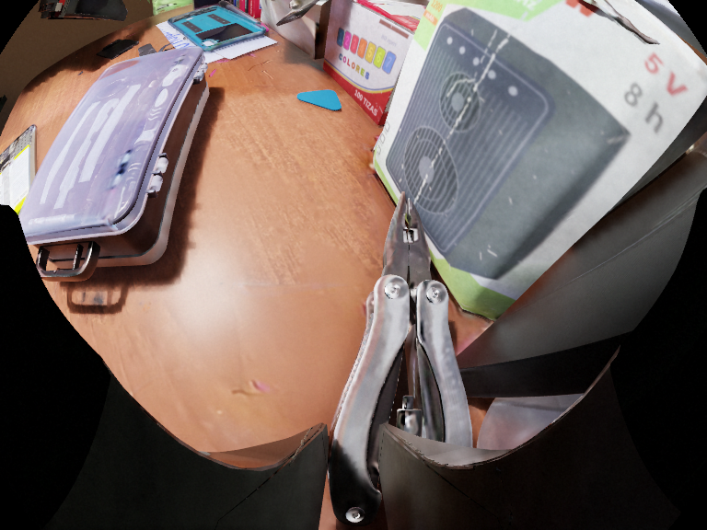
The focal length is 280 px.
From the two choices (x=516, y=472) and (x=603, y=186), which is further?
(x=603, y=186)

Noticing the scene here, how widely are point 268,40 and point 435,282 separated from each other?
11.50 inches

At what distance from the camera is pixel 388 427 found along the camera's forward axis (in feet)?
0.270

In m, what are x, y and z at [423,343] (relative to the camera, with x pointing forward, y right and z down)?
(0.105, 0.027, 0.030)

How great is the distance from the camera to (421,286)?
4.48 inches

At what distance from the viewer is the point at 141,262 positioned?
0.380 ft

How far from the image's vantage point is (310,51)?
0.216m

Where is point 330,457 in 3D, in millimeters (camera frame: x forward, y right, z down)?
(84, -8, 68)

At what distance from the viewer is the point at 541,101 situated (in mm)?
64

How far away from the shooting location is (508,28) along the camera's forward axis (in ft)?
0.190

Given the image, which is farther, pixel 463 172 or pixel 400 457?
pixel 463 172

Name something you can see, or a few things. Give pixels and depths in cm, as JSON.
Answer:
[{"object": "teal phone back cover", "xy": [213, 28], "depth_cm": 22.2}, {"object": "white paper sheet", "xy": [232, 48], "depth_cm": 20.8}, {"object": "dark flat plate", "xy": [123, 46], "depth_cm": 19.5}, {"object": "blue opening pick", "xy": [322, 101], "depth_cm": 19.1}, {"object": "tool box", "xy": [131, 121], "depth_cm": 10.2}, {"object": "silver folding multitool pliers", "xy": [364, 403], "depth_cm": 9.3}]

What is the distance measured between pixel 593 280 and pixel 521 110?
0.072 metres

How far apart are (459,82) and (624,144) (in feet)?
0.205

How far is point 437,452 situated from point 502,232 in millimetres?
87

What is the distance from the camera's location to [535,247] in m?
0.096

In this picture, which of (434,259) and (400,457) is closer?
(400,457)

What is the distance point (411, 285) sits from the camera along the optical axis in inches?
4.78
